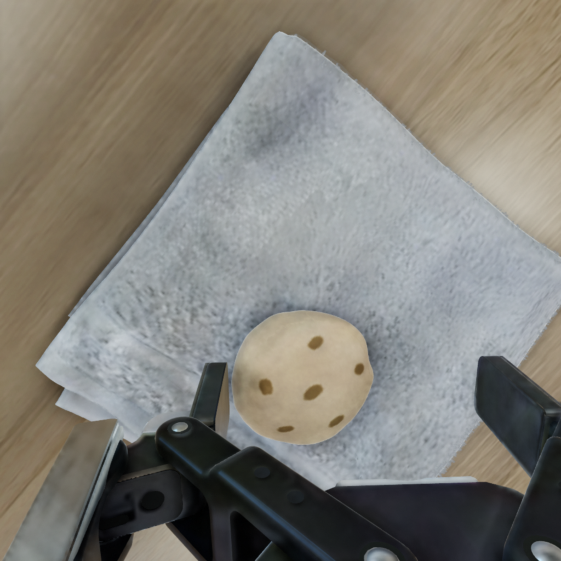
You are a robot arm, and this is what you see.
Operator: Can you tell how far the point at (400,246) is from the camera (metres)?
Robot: 0.178 m
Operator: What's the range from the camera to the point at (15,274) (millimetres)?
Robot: 194 mm
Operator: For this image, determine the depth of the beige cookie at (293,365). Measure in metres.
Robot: 0.151 m
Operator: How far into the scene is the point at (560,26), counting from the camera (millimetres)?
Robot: 191 mm
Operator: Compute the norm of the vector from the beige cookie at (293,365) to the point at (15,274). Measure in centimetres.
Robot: 13.3 cm
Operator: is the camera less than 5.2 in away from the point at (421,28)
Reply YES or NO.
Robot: NO
